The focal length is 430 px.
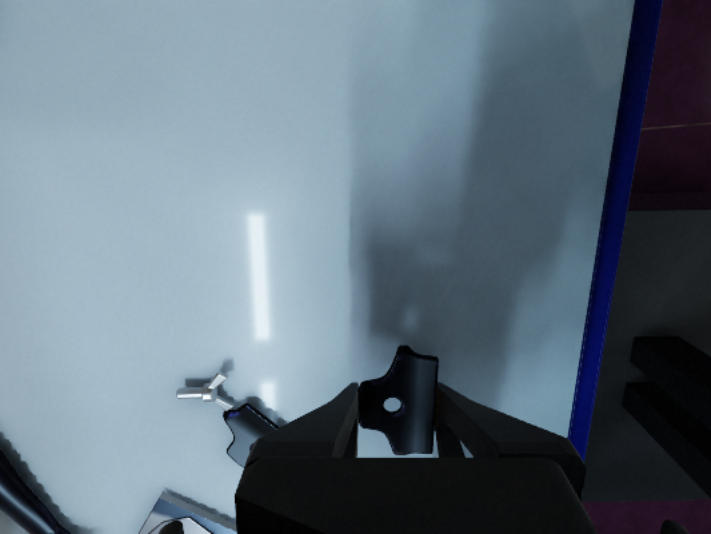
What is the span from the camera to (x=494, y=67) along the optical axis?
6.41 inches

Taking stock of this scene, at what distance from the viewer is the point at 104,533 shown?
232 mm

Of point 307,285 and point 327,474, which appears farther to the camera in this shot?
point 307,285

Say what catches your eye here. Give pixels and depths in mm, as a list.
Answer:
- silver wing screw (226,405): 204 mm
- black cap (407,434): 174 mm

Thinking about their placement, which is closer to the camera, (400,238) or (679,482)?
(400,238)

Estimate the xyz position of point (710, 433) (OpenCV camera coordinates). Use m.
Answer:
(0.551, 0.258, 0.647)

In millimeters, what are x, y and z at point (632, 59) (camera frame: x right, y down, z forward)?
(106, -79, 161)

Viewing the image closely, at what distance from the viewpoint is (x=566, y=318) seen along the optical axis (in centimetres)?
19.1

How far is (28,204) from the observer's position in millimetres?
183

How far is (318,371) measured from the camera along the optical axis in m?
0.202

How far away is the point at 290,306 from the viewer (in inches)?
7.60

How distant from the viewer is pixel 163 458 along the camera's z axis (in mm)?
218

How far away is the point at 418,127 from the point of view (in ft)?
0.557

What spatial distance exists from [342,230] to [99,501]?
0.190 metres

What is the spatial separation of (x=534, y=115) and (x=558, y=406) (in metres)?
0.135

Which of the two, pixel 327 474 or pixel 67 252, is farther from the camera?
pixel 67 252

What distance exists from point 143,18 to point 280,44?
0.051m

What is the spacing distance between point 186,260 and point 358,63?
10.8 centimetres
